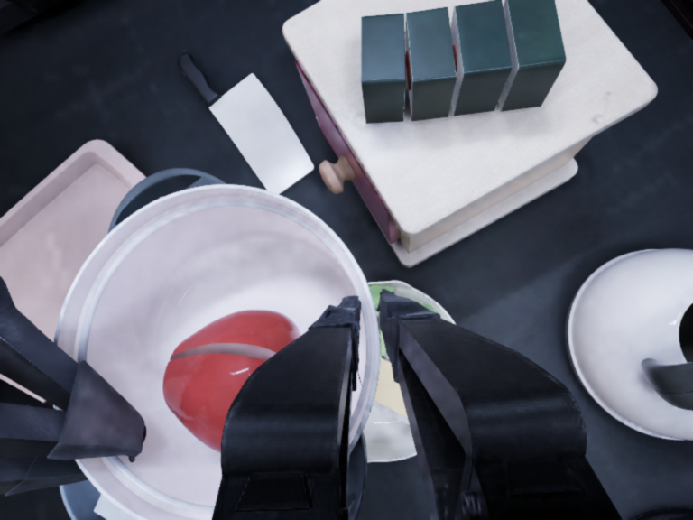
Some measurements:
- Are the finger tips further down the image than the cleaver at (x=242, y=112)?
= yes
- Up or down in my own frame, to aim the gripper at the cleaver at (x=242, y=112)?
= up
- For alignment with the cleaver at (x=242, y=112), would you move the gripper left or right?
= left
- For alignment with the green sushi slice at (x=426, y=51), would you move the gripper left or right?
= right
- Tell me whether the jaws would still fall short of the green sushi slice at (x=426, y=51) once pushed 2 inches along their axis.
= yes
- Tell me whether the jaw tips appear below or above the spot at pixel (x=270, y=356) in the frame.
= above
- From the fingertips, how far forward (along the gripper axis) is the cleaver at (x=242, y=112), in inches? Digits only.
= 9.9
